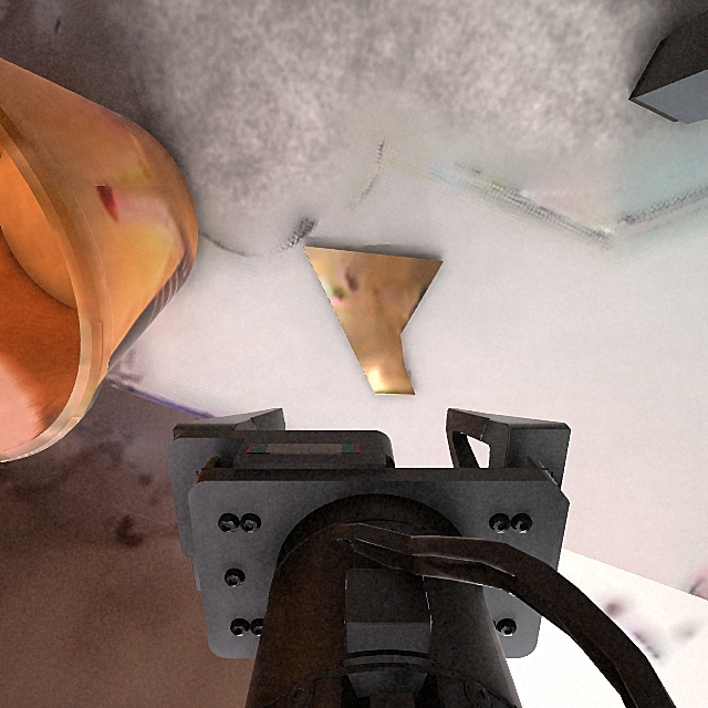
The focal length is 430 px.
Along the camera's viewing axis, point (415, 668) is 72 mm out.
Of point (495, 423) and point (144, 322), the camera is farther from point (144, 322).
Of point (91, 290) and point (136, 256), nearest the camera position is point (91, 290).
